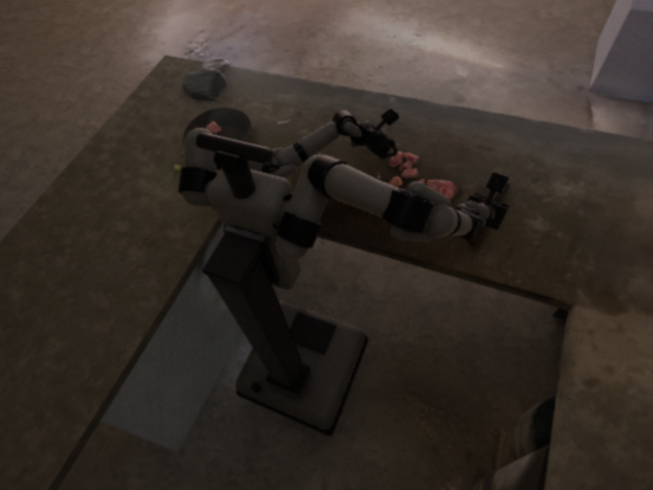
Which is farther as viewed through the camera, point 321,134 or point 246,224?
point 321,134

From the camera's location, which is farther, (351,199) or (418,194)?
(351,199)

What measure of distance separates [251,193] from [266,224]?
83mm

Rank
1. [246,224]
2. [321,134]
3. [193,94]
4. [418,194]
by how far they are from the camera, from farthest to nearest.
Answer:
[193,94] > [321,134] > [246,224] > [418,194]

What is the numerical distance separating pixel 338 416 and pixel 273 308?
85.5 centimetres

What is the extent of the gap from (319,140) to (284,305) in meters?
1.021

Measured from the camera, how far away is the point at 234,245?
1119mm

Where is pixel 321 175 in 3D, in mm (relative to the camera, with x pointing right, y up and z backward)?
(-12, 152, -979)

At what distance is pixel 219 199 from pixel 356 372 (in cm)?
129.4

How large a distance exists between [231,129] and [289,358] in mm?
914

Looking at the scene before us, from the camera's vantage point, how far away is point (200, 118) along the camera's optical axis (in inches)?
68.85

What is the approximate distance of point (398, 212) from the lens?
0.852m

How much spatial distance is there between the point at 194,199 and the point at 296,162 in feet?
1.258

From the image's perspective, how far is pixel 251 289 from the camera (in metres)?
1.145

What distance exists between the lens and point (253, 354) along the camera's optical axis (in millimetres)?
2035

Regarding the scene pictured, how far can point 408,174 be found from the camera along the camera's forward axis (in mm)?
1534

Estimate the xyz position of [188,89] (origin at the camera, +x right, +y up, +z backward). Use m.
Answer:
(-0.585, 0.659, -1.864)

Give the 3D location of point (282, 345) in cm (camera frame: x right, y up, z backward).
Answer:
(-15.4, -34.6, -153.2)

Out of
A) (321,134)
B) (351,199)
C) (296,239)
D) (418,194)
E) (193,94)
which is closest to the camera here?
(418,194)

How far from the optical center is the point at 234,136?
1.722 meters

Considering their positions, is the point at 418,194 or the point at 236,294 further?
the point at 236,294

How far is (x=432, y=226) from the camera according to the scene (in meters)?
0.892

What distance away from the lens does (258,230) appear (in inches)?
43.88
